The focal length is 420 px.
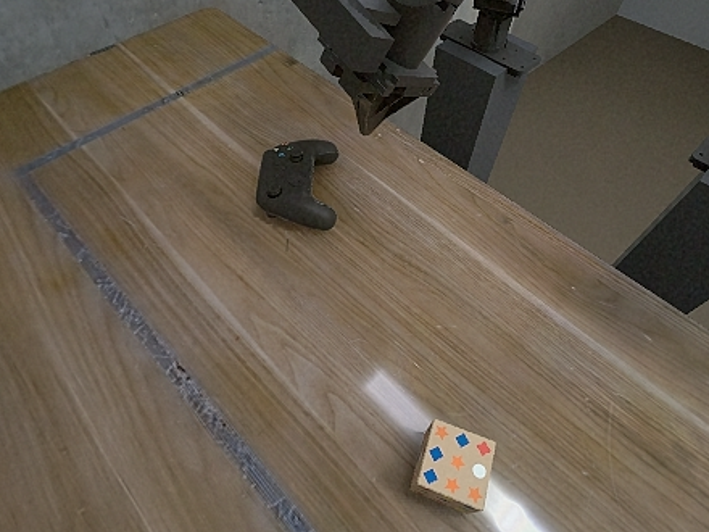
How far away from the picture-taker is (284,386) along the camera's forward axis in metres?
0.447

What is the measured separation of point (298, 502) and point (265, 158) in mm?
417

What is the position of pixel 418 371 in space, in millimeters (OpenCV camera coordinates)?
(69, 115, 455)

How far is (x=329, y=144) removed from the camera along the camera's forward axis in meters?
0.601

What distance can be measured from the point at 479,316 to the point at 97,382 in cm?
43.0

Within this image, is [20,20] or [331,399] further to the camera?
[20,20]

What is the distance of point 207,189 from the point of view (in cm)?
59.9

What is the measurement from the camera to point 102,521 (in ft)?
1.247

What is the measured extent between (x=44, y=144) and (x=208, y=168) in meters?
0.273

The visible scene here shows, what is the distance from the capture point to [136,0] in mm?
791

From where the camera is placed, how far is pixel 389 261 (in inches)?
20.95

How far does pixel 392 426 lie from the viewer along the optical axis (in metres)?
0.425

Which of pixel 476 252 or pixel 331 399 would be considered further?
pixel 476 252

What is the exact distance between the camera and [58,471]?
15.84 inches

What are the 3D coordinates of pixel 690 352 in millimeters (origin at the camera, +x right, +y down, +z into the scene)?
(376, 96, 467)

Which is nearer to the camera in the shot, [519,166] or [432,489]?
[432,489]

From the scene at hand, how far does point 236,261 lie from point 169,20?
63.7 cm
